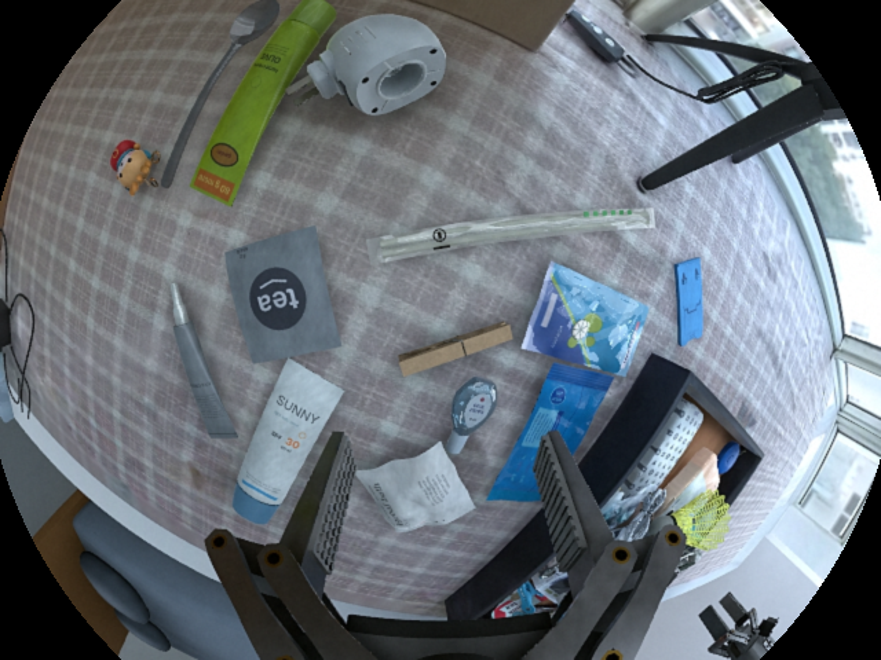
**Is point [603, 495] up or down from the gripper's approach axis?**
Down.

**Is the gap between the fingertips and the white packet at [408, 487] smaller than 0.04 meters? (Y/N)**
N.

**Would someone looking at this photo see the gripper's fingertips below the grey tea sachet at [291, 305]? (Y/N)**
Y.

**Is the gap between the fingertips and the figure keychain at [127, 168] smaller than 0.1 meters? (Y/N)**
N.

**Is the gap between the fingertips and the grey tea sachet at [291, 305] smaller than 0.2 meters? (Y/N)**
Y.

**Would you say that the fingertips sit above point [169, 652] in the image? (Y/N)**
Y.

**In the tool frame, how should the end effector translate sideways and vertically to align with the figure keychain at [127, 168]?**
Left 0.218 meters, up 0.151 meters.

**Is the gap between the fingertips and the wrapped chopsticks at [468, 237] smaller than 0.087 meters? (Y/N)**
N.

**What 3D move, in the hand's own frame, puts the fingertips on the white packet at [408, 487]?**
Left 0.024 meters, down 0.081 meters, forward 0.031 meters.

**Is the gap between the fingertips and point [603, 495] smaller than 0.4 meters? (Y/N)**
Y.

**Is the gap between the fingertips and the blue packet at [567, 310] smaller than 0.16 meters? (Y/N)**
Y.

